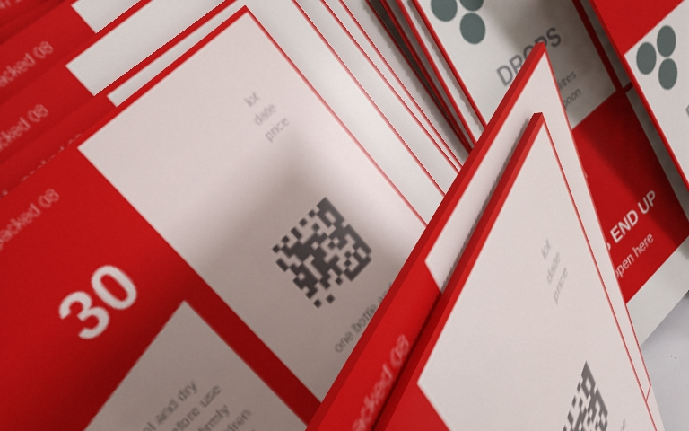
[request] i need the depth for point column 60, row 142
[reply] Around 0.146 m.
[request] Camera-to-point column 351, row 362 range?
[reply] About 0.079 m from the camera.
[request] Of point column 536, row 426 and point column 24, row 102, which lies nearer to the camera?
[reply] I'd say point column 536, row 426.
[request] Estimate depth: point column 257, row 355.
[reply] Point column 257, row 355 sits about 0.159 m away.
